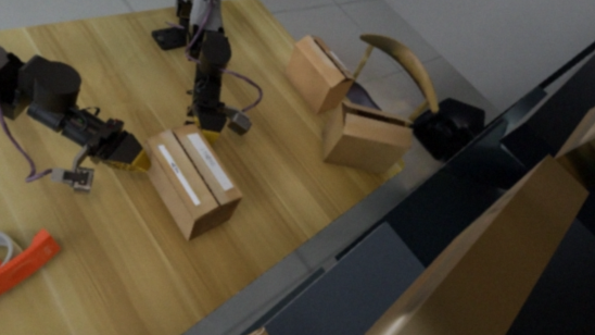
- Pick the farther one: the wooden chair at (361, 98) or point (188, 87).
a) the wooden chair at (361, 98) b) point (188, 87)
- a) the wooden chair at (361, 98)
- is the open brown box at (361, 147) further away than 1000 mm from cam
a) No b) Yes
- a) No
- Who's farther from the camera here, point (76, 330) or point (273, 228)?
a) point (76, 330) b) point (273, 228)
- b) point (273, 228)
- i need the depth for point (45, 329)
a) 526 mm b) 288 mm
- a) 526 mm
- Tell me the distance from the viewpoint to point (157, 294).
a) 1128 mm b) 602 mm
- b) 602 mm
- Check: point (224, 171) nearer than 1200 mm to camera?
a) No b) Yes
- b) Yes
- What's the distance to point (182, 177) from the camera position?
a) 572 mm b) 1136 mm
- a) 572 mm
